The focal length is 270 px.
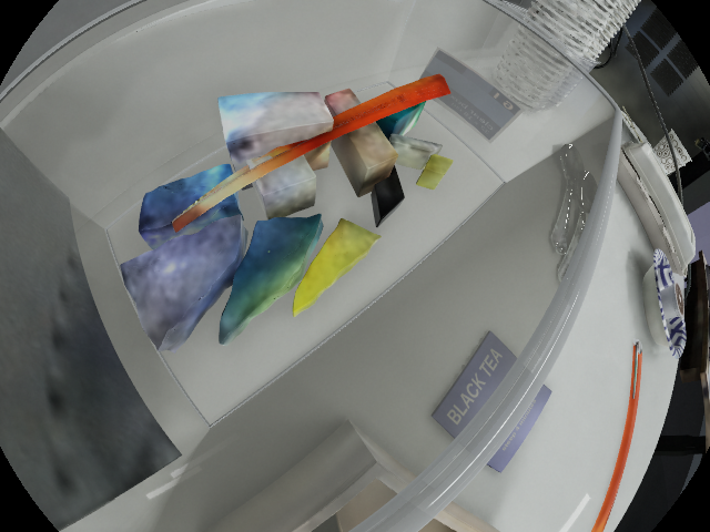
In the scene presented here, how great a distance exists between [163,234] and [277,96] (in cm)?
10.3

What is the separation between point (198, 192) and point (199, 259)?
0.129ft

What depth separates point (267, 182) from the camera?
13.1 cm

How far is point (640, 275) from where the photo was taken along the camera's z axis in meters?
0.222

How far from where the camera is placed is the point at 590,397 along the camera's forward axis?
15.4cm

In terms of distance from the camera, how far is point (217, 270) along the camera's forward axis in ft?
0.397

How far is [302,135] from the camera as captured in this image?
0.455 feet

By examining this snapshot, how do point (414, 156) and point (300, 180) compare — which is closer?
point (300, 180)

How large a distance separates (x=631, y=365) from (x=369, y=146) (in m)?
0.340

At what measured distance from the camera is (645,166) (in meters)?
0.224

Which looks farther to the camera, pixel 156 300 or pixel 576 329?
pixel 576 329

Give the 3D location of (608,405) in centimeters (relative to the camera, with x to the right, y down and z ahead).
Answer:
(23.7, 13.0, 15.4)

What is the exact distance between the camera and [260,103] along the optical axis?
0.131 m

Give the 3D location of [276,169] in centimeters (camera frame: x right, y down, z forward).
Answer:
(-4.1, -5.1, 13.5)

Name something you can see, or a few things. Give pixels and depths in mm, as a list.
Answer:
- blue-green shard (292, 241): 138 mm
- small yellow parallelogram (434, 177): 173 mm
- yellow wedge (337, 249): 147 mm
- white block (267, 126): 126 mm
- purple-blue chunk (172, 273): 116 mm

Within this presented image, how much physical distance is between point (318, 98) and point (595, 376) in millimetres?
305

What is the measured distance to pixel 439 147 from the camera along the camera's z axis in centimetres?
17.5
